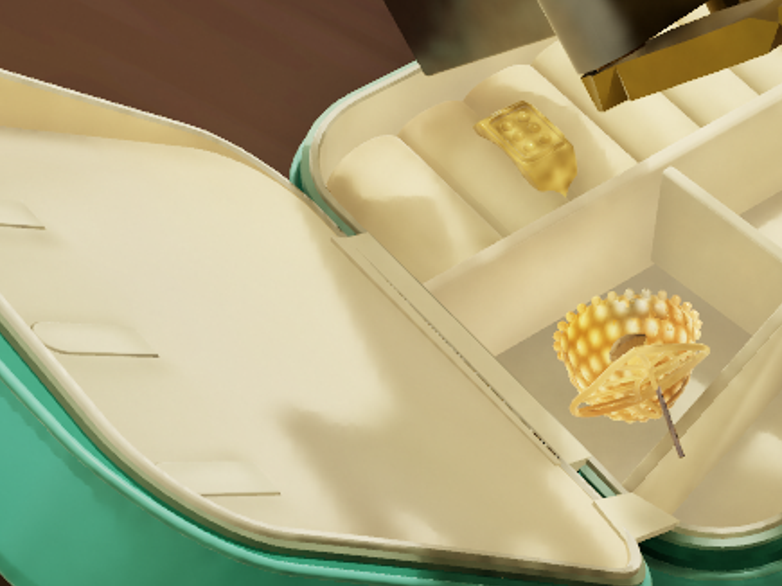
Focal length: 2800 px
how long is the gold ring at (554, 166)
0.015m.
